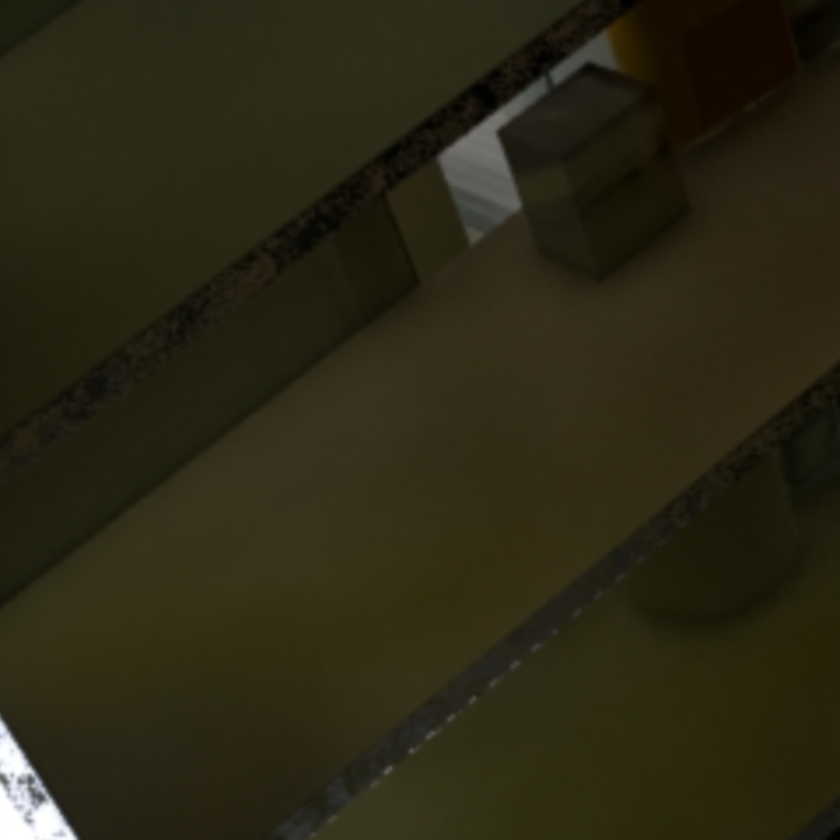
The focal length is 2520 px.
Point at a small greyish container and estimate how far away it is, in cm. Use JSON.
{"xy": [621, 176], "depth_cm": 149.0}
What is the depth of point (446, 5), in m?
1.224
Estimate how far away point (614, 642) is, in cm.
172.2
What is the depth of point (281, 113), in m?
1.205
